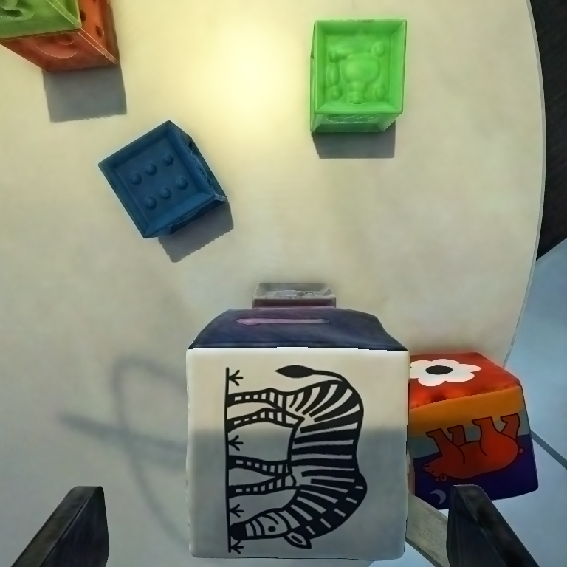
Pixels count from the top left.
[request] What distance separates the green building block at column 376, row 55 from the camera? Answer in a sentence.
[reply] The green building block at column 376, row 55 lies at roughly 9.8 inches from the camera.
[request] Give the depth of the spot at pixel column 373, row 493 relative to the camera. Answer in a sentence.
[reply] The z-distance from the camera to the spot at pixel column 373, row 493 is 5.5 inches.
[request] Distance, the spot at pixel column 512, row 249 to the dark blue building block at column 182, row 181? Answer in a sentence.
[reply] The spot at pixel column 512, row 249 and the dark blue building block at column 182, row 181 sit about 9.9 inches from each other.
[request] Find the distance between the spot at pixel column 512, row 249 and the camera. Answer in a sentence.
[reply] The distance between the lens and the spot at pixel column 512, row 249 is 12.4 inches.
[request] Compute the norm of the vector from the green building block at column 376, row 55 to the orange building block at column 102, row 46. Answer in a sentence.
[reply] The 3D distance between the green building block at column 376, row 55 and the orange building block at column 102, row 46 comes to 7.4 inches.
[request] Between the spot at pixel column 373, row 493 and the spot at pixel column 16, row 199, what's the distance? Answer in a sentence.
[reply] The straight-line distance between the spot at pixel column 373, row 493 and the spot at pixel column 16, row 199 is 12.8 inches.
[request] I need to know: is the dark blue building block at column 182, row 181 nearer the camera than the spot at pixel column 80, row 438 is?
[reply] yep
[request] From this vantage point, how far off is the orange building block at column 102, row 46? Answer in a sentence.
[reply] The distance between the lens and the orange building block at column 102, row 46 is 11.2 inches.
